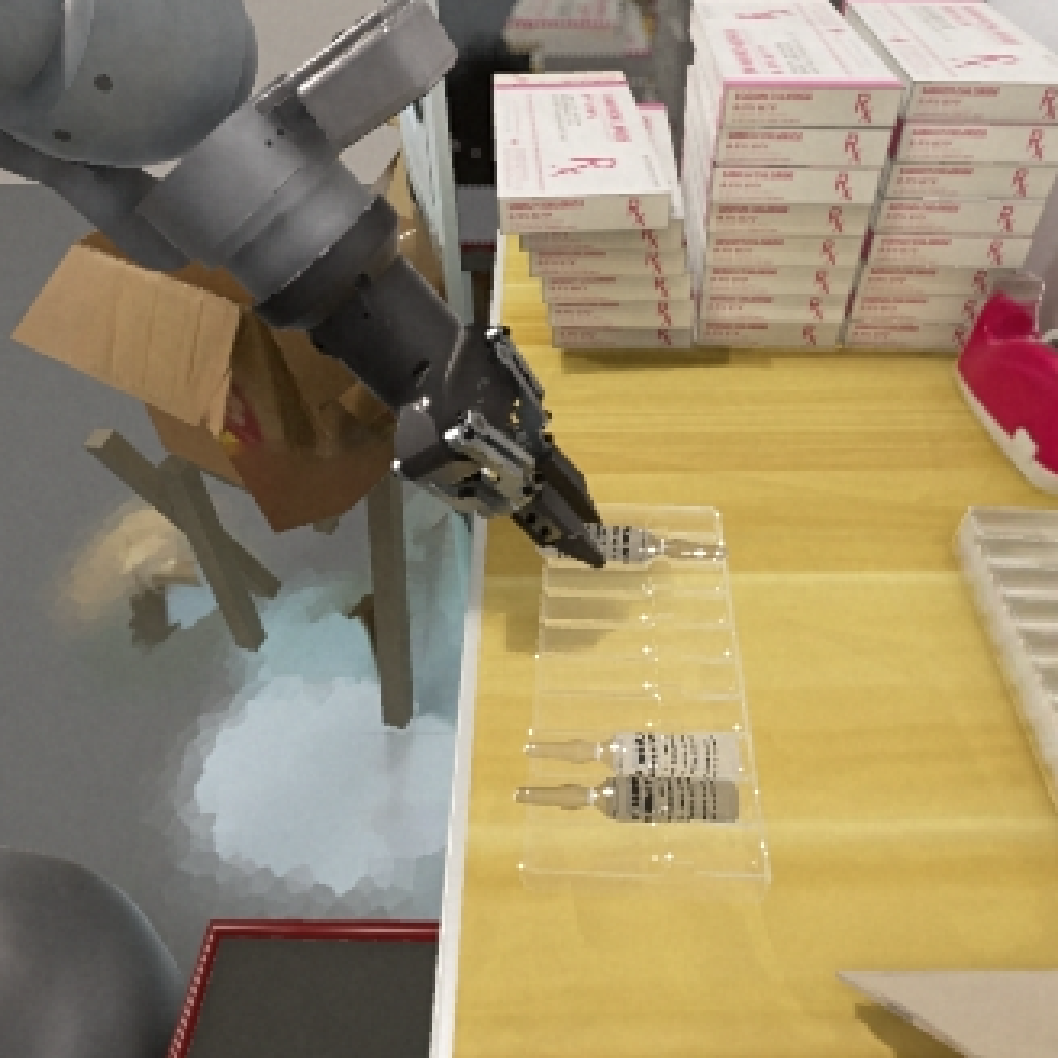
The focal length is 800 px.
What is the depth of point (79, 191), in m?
0.299
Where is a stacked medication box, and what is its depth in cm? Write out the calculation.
Position in the image: (830, 75)
Endpoints: (700, 64), (887, 64)
Span in pixels = 887 - 700 = 187 px
True span: about 12.0 cm
Distance from the camera = focal length * true span / span in pixels = 800 * 12.0 / 187 = 51.3 cm
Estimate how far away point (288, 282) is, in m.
0.292
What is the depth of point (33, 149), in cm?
28.3
